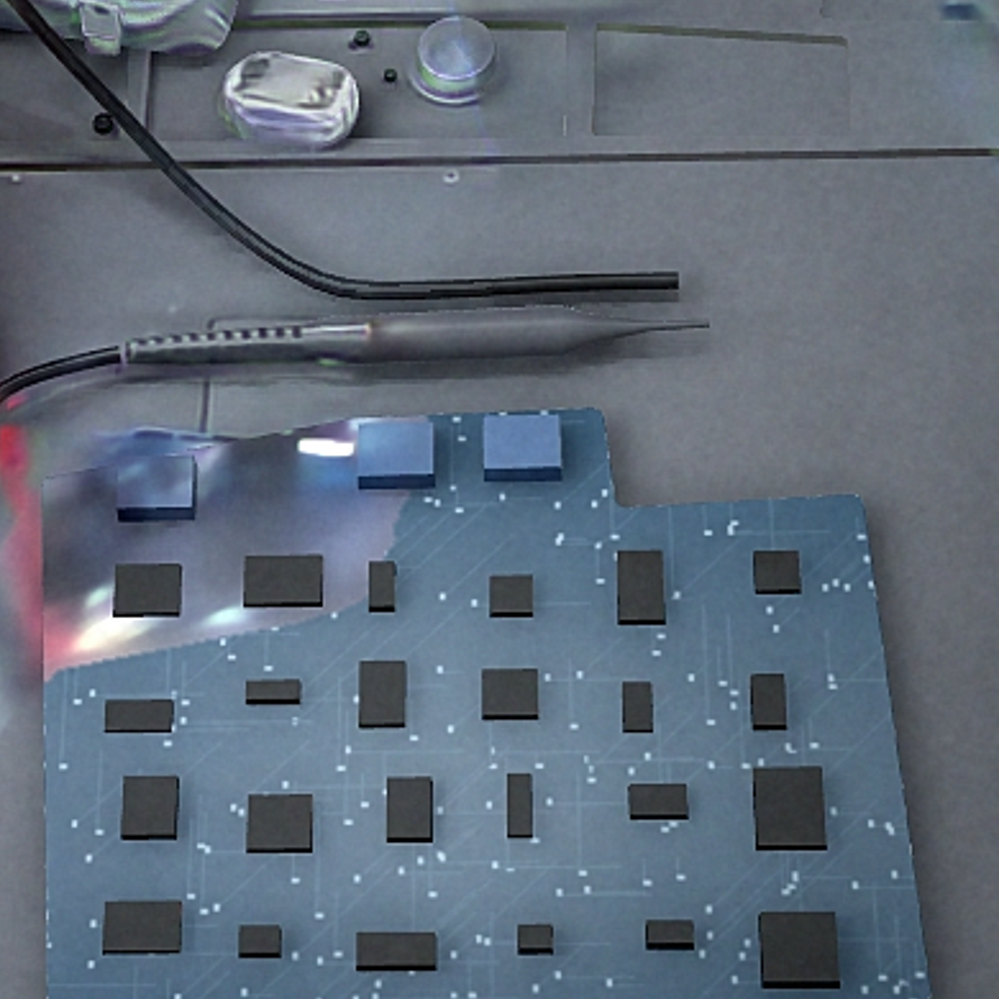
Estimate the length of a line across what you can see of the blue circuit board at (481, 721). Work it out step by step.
Real size: about 15.5 cm
Opposite edges: (44, 744), (890, 701)
Apparent size = sqrt((890 - 44)^2 + (744 - 701)^2) = 847 px
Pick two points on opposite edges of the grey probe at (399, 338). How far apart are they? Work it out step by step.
Real size: about 11.4 cm
Opposite edges: (125, 353), (709, 322)
Apparent size = sqrt((709 - 125)^2 + (353 - 322)^2) = 585 px
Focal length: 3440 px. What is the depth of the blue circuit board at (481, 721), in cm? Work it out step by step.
Depth = focal length * real size / apparent size = 3440 * 15.5 / 847 = 63.0 cm
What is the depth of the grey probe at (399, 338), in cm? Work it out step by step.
Depth = focal length * real size / apparent size = 3440 * 11.4 / 585 = 67.0 cm
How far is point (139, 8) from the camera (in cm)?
70.7
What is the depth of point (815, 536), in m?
0.644
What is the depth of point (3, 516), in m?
0.670
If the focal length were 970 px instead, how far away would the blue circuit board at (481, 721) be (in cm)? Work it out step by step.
Depth = focal length * real size / apparent size = 970 * 15.5 / 847 = 17.8 cm
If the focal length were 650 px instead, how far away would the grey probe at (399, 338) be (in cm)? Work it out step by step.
Depth = focal length * real size / apparent size = 650 * 11.4 / 585 = 12.7 cm
